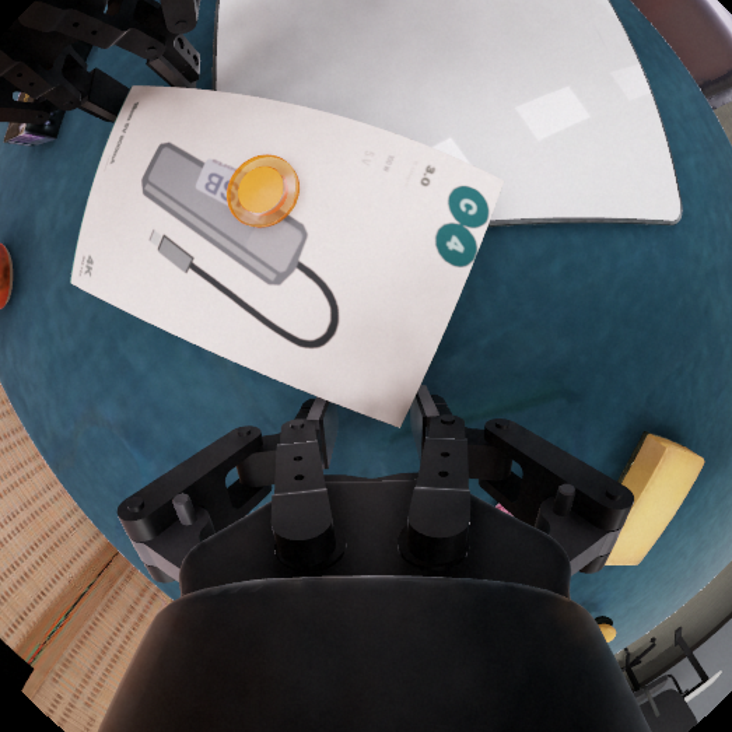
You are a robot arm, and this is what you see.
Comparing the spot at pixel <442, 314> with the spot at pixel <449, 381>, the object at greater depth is the spot at pixel <449, 381>.
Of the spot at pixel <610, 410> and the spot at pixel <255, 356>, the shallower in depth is the spot at pixel <255, 356>.
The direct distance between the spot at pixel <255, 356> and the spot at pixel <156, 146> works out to 0.111 m.
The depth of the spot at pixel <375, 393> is 0.137 m.
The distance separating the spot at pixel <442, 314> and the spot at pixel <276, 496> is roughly 0.091 m.
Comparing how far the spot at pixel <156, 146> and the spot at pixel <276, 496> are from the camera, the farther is the spot at pixel <156, 146>.
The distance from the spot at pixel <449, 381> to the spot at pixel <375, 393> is 0.064 m.
